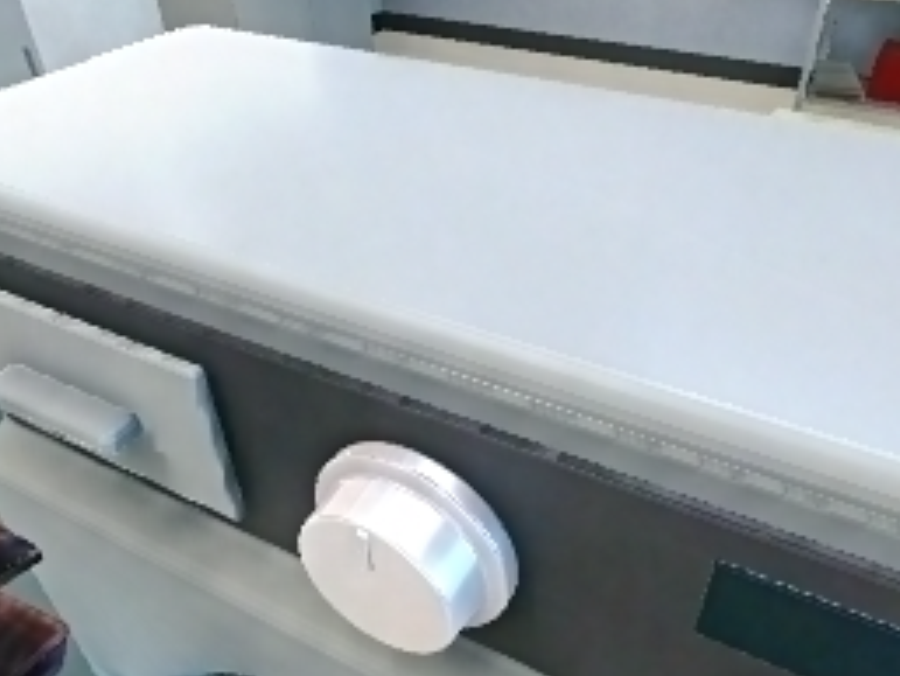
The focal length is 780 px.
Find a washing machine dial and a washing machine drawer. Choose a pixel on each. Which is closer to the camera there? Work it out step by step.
Washing machine dial: pixel (386, 541), depth ≈ 15.0 cm
Washing machine drawer: pixel (85, 380), depth ≈ 20.5 cm
Depths: 15.0 < 20.5
Closer: washing machine dial
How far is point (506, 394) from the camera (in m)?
0.14
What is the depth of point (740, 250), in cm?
15.7
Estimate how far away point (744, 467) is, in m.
0.12
